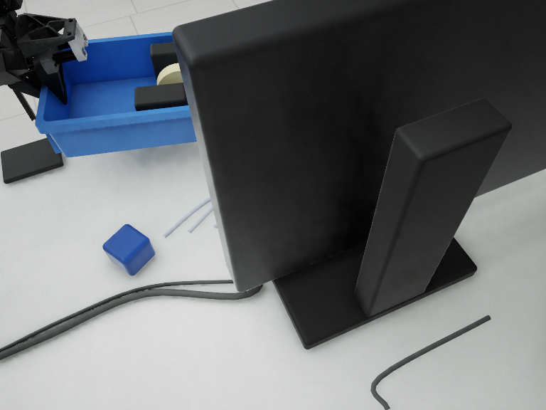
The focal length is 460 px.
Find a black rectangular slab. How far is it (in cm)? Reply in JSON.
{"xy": [33, 164], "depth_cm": 71.6}
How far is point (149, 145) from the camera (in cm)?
65.1
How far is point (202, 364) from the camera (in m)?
0.537
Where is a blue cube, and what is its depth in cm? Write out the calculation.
Location: (126, 242)
Opposite edges: (114, 234), (145, 264)
Apparent size = √((145 - 114)² + (264 - 234)²) = 43 px
Real size ≈ 5.6 cm
Depth = focal length · real size / apparent size = 460 · 5.6 / 43 = 59.9 cm
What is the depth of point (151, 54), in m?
0.666
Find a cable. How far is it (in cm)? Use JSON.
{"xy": [205, 295], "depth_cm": 57.7}
